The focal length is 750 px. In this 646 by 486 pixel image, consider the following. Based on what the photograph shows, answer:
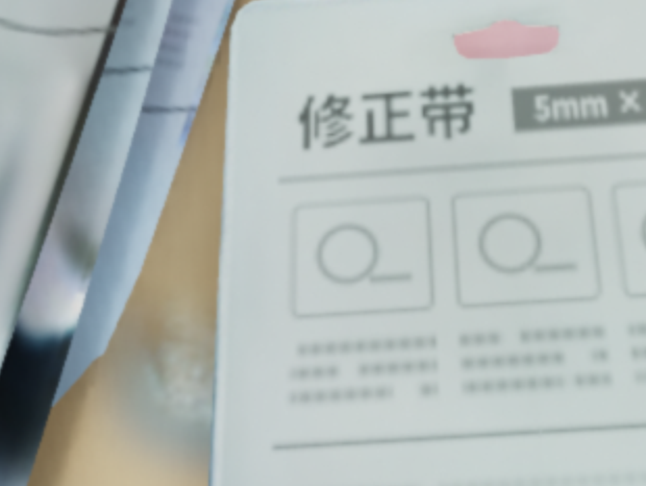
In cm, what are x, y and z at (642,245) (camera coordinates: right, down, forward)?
(4.4, 0.0, 9.8)

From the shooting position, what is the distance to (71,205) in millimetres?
133

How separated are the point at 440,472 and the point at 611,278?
35mm

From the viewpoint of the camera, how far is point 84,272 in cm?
12.9

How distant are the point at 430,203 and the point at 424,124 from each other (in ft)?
0.04

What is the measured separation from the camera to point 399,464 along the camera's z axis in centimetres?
9.6

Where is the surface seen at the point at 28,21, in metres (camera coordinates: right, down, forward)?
(-0.045, -0.035, 0.129)

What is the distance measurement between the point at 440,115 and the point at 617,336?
1.63 inches

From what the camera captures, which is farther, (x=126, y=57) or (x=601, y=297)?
(x=126, y=57)

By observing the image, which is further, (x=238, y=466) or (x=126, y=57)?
(x=126, y=57)

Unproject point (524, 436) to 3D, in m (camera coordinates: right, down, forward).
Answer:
(0.026, 0.025, 0.094)

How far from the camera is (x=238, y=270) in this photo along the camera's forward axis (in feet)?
0.36

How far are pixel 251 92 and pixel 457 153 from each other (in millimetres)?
34

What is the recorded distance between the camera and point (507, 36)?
0.426ft

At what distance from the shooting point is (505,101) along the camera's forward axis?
0.11 meters

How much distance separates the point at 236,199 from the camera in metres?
0.11

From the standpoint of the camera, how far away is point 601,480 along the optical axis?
0.297 feet

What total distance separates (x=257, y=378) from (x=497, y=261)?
3.6 cm

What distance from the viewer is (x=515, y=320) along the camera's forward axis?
0.10 m
